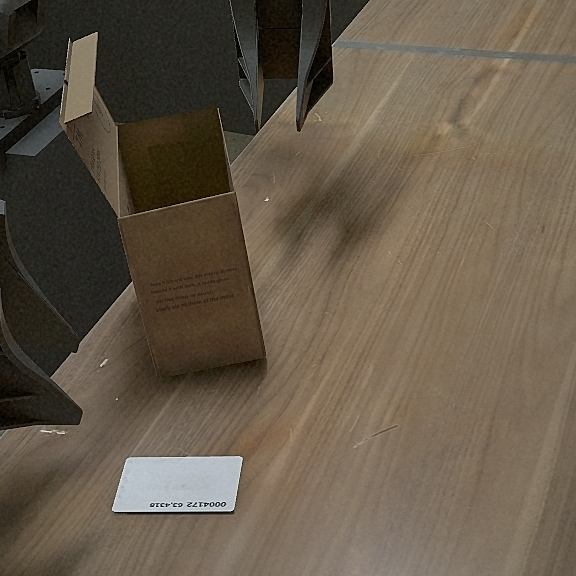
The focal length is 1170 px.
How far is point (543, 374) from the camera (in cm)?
87.9
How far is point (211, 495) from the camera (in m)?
0.809
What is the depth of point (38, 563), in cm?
77.8
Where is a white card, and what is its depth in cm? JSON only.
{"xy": [220, 478], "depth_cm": 82.2}
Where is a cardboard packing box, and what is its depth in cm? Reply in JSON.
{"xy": [200, 245], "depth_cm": 86.1}
